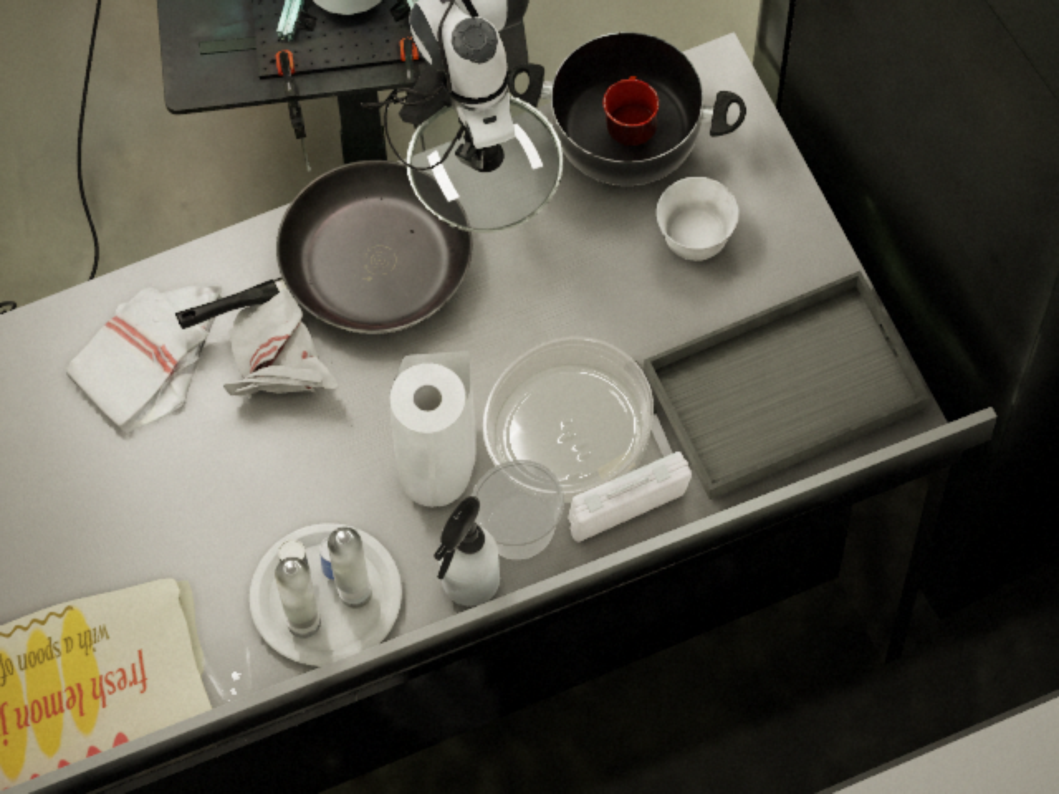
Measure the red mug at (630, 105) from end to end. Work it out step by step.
Actual size ≈ 10.8 cm
Endpoints: (630, 78), (630, 145)
Apparent size = 145 - 78 = 67 px
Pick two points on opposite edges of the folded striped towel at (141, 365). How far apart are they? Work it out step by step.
Actual size ≈ 27.0 cm
Endpoints: (103, 411), (208, 286)
Apparent size = √((208 - 103)² + (411 - 286)²) = 163 px
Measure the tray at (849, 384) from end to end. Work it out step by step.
Actual size ≈ 39.1 cm
Endpoints: (675, 430), (896, 336)
Apparent size = √((896 - 675)² + (430 - 336)²) = 240 px
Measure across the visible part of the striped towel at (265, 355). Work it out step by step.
Actual size ≈ 15.0 cm
Endpoints: (242, 309), (283, 391)
Apparent size = √((283 - 242)² + (391 - 309)²) = 92 px
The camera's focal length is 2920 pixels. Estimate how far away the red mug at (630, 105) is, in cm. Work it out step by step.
Depth = focal length · actual size / apparent size = 2920 · 10.8 / 67 = 470.7 cm
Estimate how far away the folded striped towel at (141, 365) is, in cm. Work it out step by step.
Depth = focal length · actual size / apparent size = 2920 · 27.0 / 163 = 483.7 cm
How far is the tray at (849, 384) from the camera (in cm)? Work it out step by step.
Depth = focal length · actual size / apparent size = 2920 · 39.1 / 240 = 475.7 cm
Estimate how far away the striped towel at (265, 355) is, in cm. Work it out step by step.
Depth = focal length · actual size / apparent size = 2920 · 15.0 / 92 = 476.1 cm
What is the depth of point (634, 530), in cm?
447.5
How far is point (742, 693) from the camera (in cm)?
534.3
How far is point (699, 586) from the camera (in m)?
5.17
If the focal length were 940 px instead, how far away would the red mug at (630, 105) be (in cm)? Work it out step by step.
Depth = focal length · actual size / apparent size = 940 · 10.8 / 67 = 151.5 cm
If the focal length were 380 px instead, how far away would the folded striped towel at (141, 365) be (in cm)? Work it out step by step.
Depth = focal length · actual size / apparent size = 380 · 27.0 / 163 = 62.9 cm
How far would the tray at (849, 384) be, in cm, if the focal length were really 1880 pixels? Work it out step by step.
Depth = focal length · actual size / apparent size = 1880 · 39.1 / 240 = 306.3 cm
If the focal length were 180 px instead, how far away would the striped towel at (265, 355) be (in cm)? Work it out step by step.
Depth = focal length · actual size / apparent size = 180 · 15.0 / 92 = 29.3 cm
